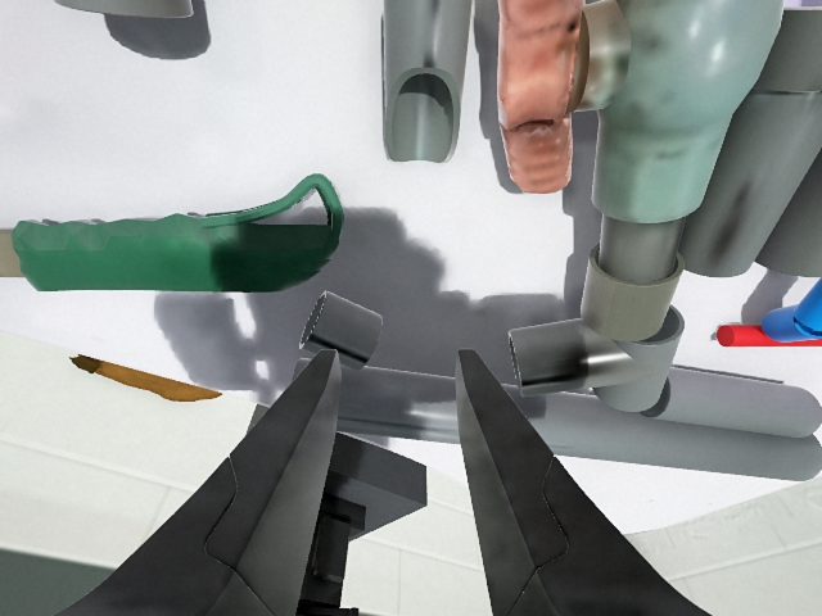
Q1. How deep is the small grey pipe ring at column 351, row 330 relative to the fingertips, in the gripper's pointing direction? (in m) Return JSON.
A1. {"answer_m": 0.054}

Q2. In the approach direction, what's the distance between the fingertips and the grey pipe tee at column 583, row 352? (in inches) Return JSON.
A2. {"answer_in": 1.9}

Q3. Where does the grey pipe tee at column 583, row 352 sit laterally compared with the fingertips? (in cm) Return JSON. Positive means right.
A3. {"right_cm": 7.9}

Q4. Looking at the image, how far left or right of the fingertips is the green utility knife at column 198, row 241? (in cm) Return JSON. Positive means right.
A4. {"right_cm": -7.5}

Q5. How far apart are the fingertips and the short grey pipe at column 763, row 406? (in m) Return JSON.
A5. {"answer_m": 0.213}

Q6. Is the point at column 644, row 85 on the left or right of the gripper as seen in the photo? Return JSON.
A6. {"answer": "right"}

